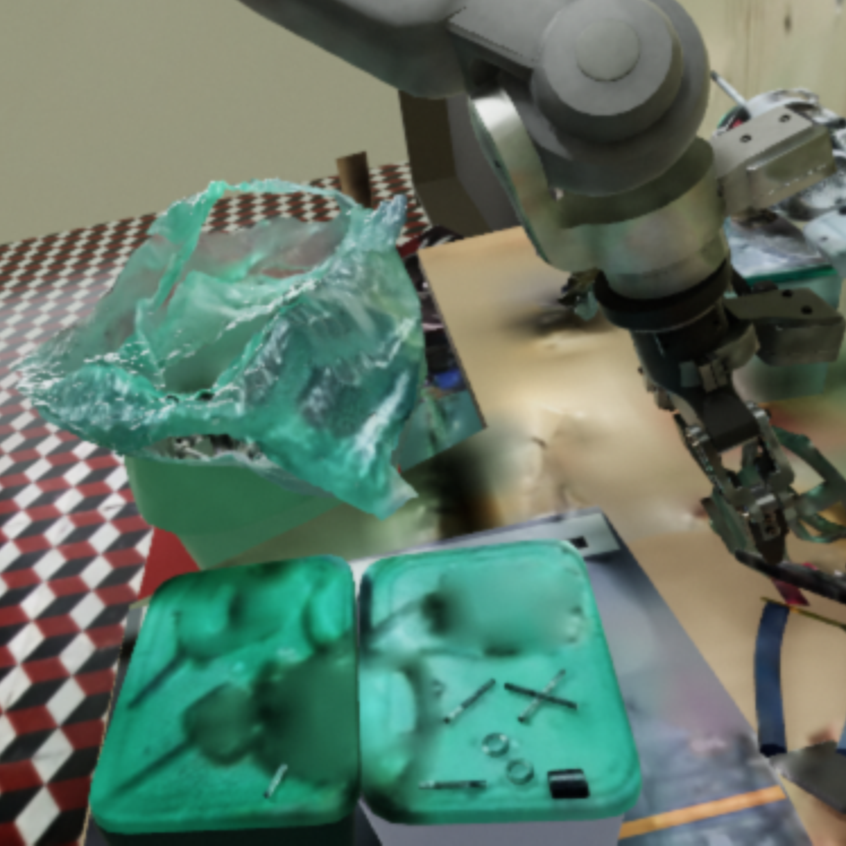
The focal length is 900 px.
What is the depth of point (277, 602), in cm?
53.9
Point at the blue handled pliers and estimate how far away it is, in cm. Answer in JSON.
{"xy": [808, 765], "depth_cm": 45.9}
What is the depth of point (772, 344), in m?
0.479
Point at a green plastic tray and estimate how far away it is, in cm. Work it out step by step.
Position in the image: (421, 734)
Opposite edges: (360, 695), (619, 691)
Span in pixels = √((619 − 360)² + (695 − 691)²) = 259 px
Real span ≈ 13.4 cm
Depth = focal length × real span ÷ span in pixels = 900 × 13.4 ÷ 259 = 46.6 cm
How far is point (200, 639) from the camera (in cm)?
52.5
